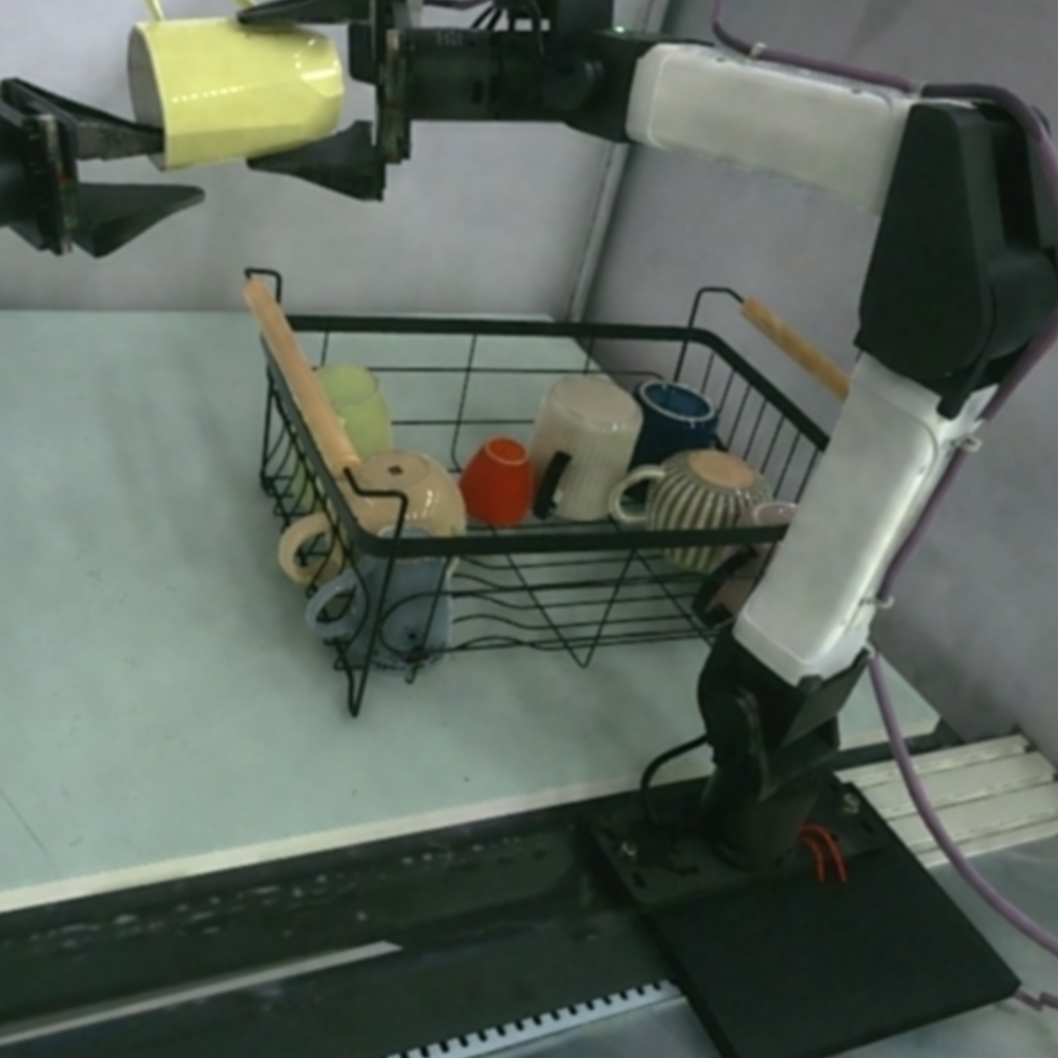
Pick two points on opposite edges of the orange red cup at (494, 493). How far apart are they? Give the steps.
Physical size ≈ 7.3 cm
Edge pixels: (494, 437), (494, 525)
Apparent size = 525 - 437 = 88 px
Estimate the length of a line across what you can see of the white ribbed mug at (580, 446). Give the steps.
Physical size ≈ 12.5 cm
Edge pixels: (557, 516), (603, 378)
Apparent size = √((603 - 557)² + (516 - 378)²) = 145 px
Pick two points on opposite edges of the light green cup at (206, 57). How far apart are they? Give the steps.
Physical size ≈ 12.4 cm
Edge pixels: (127, 71), (328, 37)
Apparent size = √((328 - 127)² + (71 - 37)²) = 204 px
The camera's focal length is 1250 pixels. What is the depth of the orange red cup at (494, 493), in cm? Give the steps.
Depth = focal length · physical size / apparent size = 1250 · 7.3 / 88 = 103.7 cm
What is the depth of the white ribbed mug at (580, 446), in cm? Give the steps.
Depth = focal length · physical size / apparent size = 1250 · 12.5 / 145 = 107.8 cm
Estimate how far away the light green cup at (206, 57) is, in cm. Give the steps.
Depth = focal length · physical size / apparent size = 1250 · 12.4 / 204 = 76.0 cm
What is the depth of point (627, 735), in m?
0.880
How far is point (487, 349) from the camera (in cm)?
137.5
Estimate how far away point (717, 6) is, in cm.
73.4
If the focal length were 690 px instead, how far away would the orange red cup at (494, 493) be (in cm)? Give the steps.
Depth = focal length · physical size / apparent size = 690 · 7.3 / 88 = 57.2 cm
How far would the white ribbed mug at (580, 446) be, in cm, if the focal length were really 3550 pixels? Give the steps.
Depth = focal length · physical size / apparent size = 3550 · 12.5 / 145 = 306.0 cm
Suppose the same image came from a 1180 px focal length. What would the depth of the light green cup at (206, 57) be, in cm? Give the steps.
Depth = focal length · physical size / apparent size = 1180 · 12.4 / 204 = 71.7 cm
